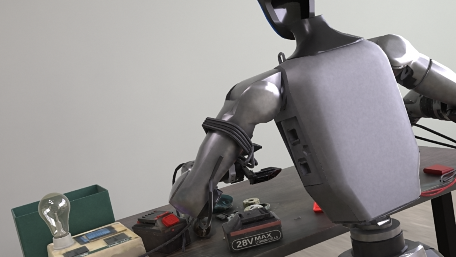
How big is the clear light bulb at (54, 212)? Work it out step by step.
Physical size ≈ 8.7 cm
Endpoints: (54, 192), (54, 236)
Size in the image = 236 - 192 = 44 px
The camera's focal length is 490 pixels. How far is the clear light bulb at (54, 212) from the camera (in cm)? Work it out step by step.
Distance = focal length × physical size / size in the image = 490 × 8.7 / 44 = 96.9 cm
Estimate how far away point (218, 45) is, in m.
2.587
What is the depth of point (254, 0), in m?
2.664
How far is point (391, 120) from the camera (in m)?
0.811
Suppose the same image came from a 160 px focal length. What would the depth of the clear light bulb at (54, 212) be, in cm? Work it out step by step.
Distance = focal length × physical size / size in the image = 160 × 8.7 / 44 = 31.6 cm
